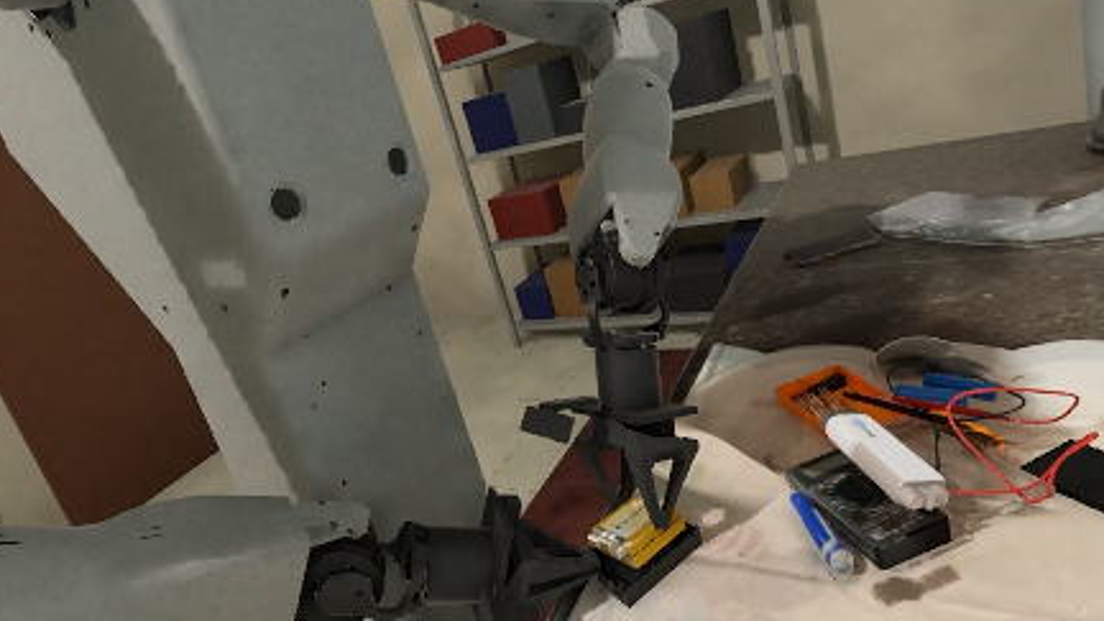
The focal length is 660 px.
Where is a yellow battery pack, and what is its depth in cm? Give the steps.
Pixel: (617, 530)
Edges: (620, 508), (656, 551)
Apparent size = √((656 - 620)² + (551 - 508)²) = 56 px
Real size ≈ 5.0 cm
Depth = focal length × real size / apparent size = 660 × 5.0 / 56 = 58.9 cm
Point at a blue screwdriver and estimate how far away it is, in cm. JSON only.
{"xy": [839, 553], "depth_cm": 50.9}
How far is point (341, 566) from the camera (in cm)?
48.0
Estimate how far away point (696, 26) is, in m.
2.195
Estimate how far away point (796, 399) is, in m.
0.743
